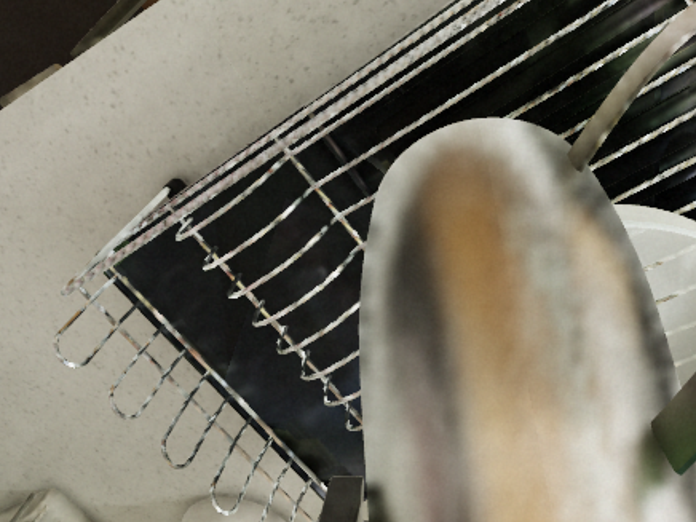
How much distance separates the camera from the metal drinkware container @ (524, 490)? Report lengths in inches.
4.3 inches
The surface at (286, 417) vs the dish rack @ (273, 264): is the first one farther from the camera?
yes
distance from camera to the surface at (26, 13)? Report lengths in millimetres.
1011 millimetres
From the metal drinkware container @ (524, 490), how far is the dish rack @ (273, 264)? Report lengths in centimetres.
39.6 centimetres
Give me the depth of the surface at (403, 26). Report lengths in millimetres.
439 millimetres
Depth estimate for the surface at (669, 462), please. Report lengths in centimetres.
11.5 centimetres
